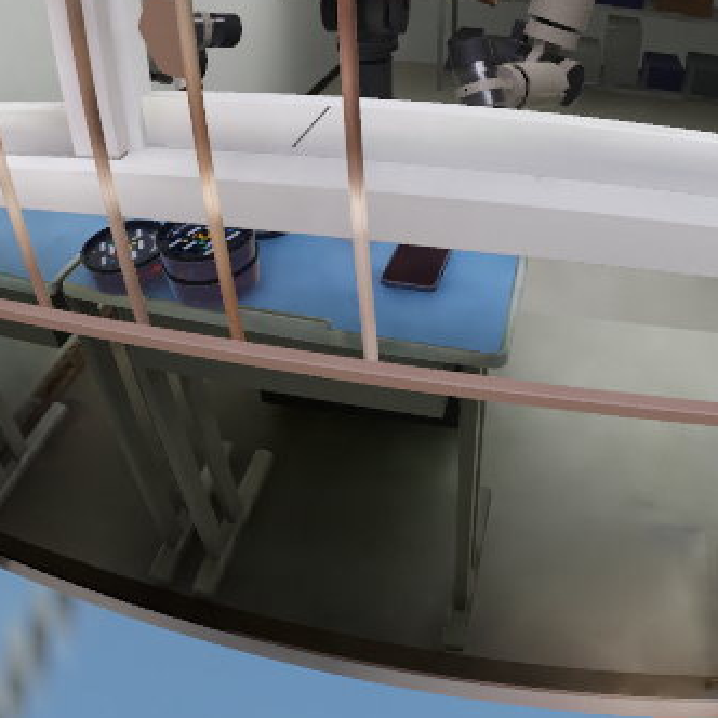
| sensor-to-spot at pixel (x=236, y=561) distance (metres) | 1.46 |
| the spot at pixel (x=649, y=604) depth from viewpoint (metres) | 1.29 |
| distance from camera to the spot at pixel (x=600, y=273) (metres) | 2.16 |
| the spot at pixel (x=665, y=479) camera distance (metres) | 1.52 |
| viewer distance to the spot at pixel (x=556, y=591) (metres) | 1.34 |
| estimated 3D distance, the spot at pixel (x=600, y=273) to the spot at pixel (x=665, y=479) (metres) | 0.85 |
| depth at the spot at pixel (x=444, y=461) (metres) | 1.63 |
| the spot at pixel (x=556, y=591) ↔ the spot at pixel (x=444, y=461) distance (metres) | 0.42 |
